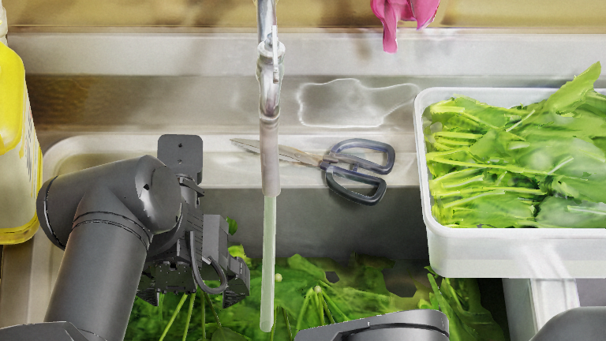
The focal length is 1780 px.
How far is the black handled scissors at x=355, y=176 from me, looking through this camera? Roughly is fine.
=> Its depth is about 2.0 meters.
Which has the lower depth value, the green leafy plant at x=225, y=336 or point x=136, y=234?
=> Point x=136, y=234, I think.
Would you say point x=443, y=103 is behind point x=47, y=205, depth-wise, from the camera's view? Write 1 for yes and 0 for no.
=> 1
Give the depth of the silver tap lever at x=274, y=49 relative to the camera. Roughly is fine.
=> About 1.7 meters from the camera.
